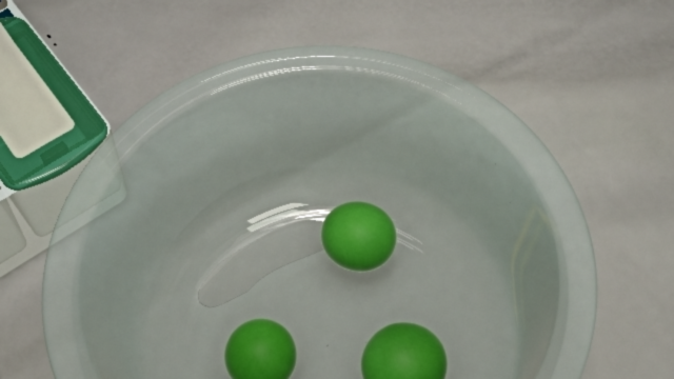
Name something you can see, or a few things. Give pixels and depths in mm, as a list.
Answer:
- green ball (372,237): 251 mm
- green pretend pill (262,359): 238 mm

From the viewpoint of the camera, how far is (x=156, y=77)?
30.1 centimetres

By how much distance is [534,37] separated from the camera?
30.4cm

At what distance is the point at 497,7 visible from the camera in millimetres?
309

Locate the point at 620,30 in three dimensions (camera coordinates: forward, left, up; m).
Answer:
(0.304, -0.075, 0.042)

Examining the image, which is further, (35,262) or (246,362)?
(35,262)

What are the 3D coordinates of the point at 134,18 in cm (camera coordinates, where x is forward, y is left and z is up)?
(31.0, 5.4, 4.6)

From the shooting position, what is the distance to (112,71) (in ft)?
0.991

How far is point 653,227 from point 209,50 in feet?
0.399

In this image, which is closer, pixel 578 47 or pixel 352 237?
pixel 352 237

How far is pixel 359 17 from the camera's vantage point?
12.15 inches

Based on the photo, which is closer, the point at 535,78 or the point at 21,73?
the point at 21,73

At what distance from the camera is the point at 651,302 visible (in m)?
0.264

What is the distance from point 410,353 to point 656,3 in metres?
0.131

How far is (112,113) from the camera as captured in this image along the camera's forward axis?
0.295m

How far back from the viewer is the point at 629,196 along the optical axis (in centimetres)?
27.8

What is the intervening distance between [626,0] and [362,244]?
11.1 cm
